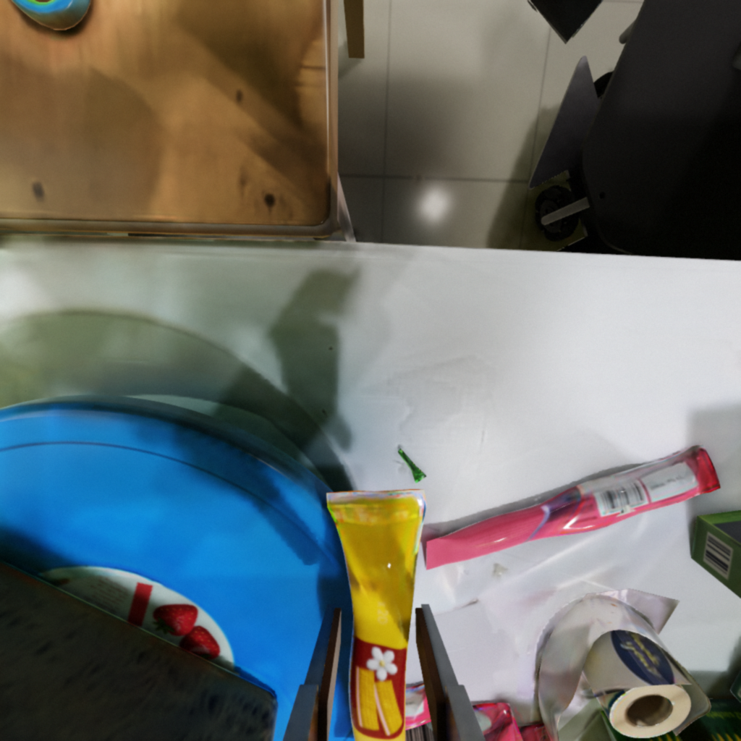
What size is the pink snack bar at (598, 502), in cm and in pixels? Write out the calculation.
Actual size ≈ 21.5 cm
Opposite edges: (426, 560), (713, 465)
Apparent size = √((713 - 426)² + (560 - 465)²) = 302 px
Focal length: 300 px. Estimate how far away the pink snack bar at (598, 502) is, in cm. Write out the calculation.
Depth = focal length × actual size / apparent size = 300 × 21.5 / 302 = 21.4 cm
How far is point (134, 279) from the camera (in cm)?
18.7
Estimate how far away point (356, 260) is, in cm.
18.4
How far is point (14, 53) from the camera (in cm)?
14.2
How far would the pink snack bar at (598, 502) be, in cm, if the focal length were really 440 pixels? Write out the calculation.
Depth = focal length × actual size / apparent size = 440 × 21.5 / 302 = 31.3 cm
